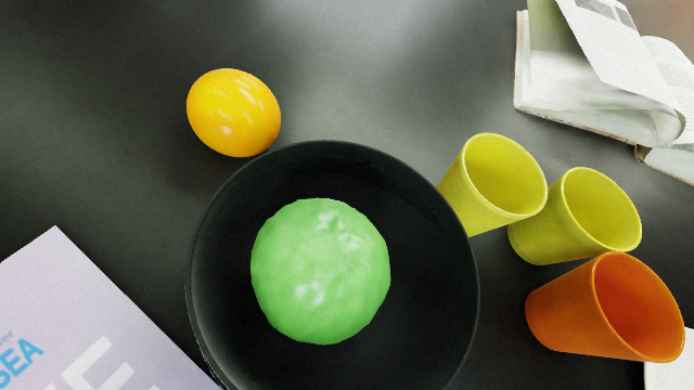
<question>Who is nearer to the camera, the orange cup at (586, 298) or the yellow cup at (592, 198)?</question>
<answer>The orange cup.</answer>
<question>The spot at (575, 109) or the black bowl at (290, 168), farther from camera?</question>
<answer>The spot at (575, 109).</answer>
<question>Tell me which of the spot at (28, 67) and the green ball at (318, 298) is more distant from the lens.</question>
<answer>The spot at (28, 67).</answer>
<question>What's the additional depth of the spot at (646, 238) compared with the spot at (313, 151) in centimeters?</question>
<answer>17.2cm.</answer>
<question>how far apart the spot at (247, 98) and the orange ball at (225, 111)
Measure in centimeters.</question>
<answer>2.1cm.</answer>
